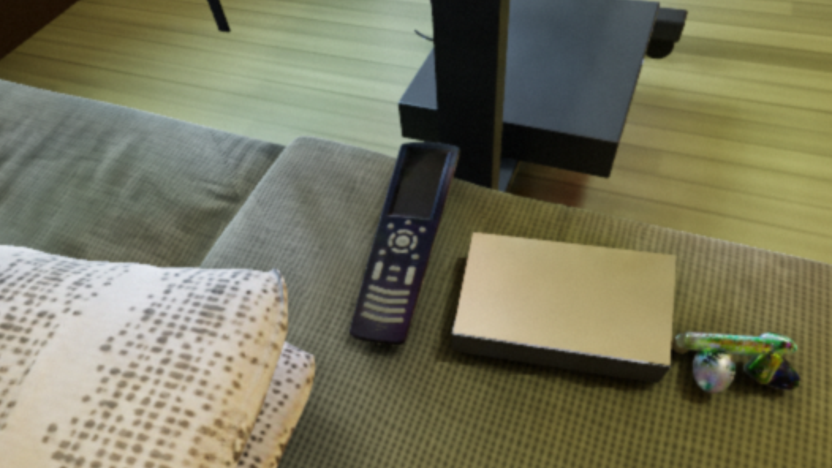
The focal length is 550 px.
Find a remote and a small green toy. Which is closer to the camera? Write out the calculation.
Remote: pixel (419, 206), depth ≈ 53.4 cm
Small green toy: pixel (783, 375), depth ≈ 41.4 cm
Compare the depths: 41.4 < 53.4
Closer: small green toy
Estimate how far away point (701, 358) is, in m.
0.43
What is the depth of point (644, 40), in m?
1.16
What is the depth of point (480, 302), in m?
0.46
